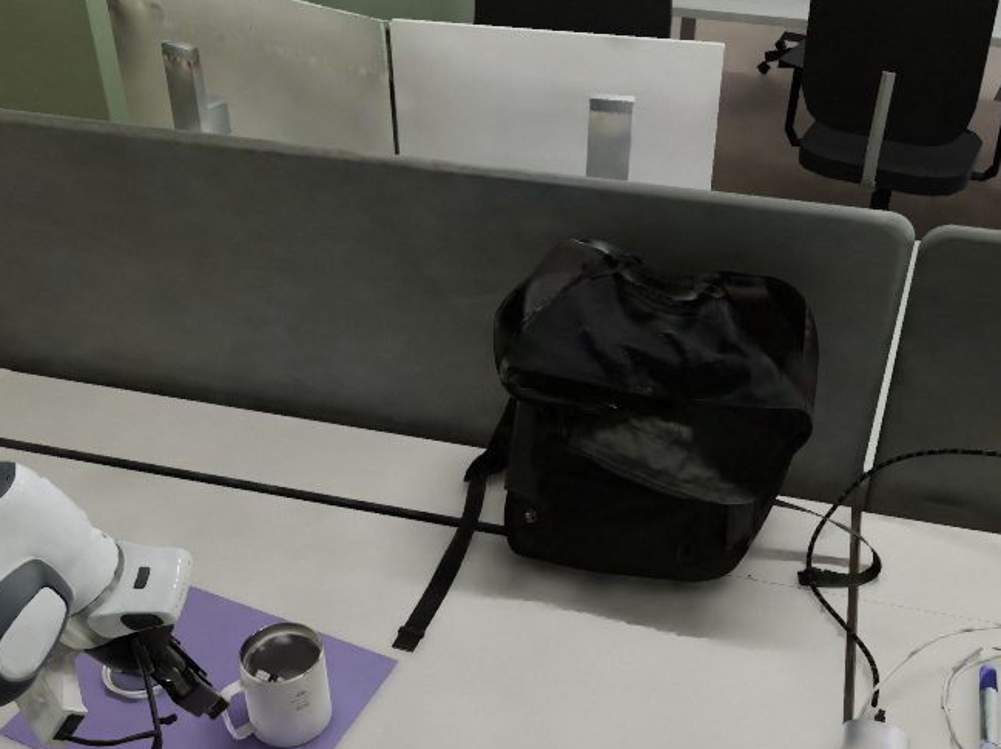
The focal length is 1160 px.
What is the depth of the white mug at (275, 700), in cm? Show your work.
Physical size ≈ 12.5 cm
Endpoints: (266, 626), (281, 747)
Size in the image = √((281 − 266)² + (747 − 626)²) = 122 px
Distance from the camera = focal length × physical size ÷ size in the image = 1160 × 12.5 ÷ 122 = 118.9 cm
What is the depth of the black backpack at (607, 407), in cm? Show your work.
Physical size ≈ 40.7 cm
Endpoints: (583, 239), (632, 576)
Size in the image = √((632 − 583)² + (576 − 239)²) = 341 px
Distance from the camera = focal length × physical size ÷ size in the image = 1160 × 40.7 ÷ 341 = 138.5 cm
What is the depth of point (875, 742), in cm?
116.9
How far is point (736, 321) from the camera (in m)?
1.303
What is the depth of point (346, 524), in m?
1.494
